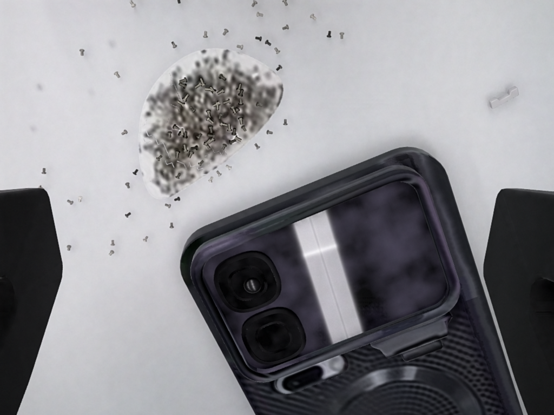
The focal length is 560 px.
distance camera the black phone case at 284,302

approximately 15.8cm

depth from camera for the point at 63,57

approximately 14.5cm

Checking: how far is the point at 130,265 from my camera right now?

approximately 16.6cm

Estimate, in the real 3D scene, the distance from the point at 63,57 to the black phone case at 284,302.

approximately 8.9cm

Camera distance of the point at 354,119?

approximately 15.4cm

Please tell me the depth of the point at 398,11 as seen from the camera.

approximately 14.5cm

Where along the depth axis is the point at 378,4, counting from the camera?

approximately 14.4cm

